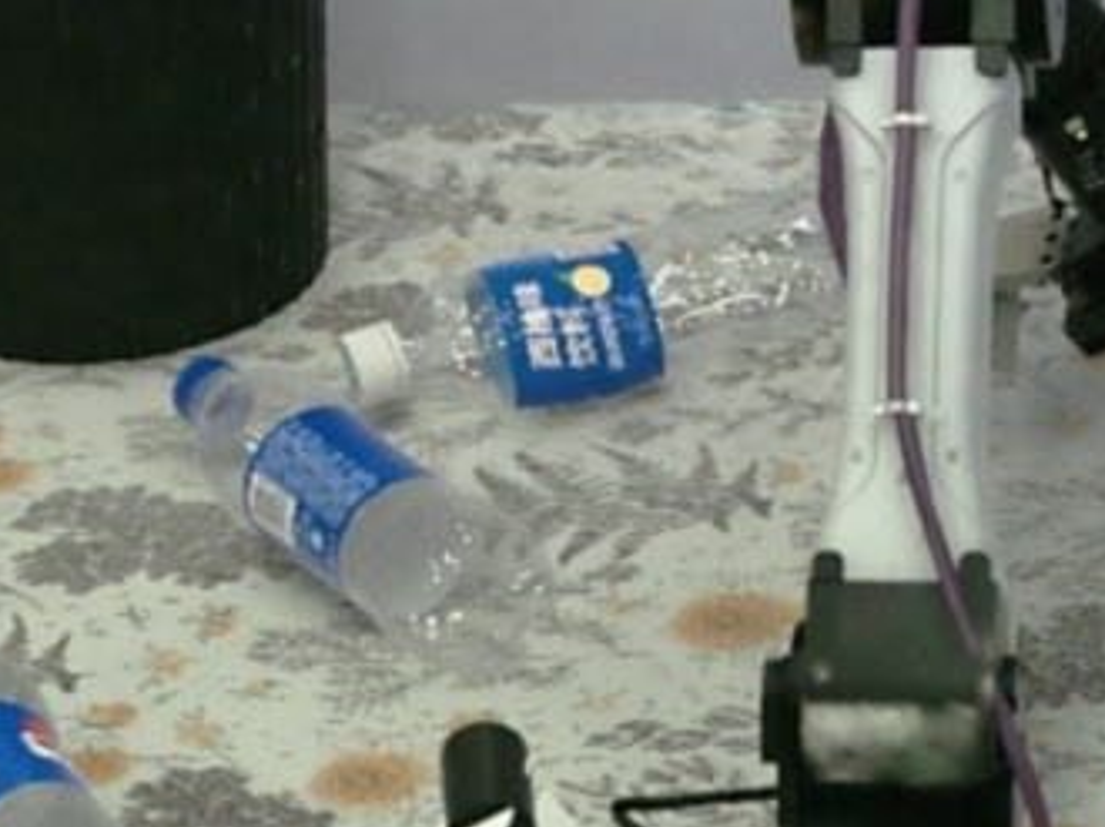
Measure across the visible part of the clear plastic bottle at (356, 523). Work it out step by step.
Real span ≈ 5.6 cm
Endpoints: (319, 575), (404, 456)
Span in pixels = √((404 - 319)² + (575 - 456)²) = 146 px
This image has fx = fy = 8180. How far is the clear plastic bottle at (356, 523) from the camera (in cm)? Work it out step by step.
Distance = focal length × real span / span in pixels = 8180 × 5.6 / 146 = 313.8 cm
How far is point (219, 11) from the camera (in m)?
3.300
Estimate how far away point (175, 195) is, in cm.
332.7
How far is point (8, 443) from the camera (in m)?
3.301
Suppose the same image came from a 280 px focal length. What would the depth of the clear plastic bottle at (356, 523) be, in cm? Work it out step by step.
Distance = focal length × real span / span in pixels = 280 × 5.6 / 146 = 10.7 cm
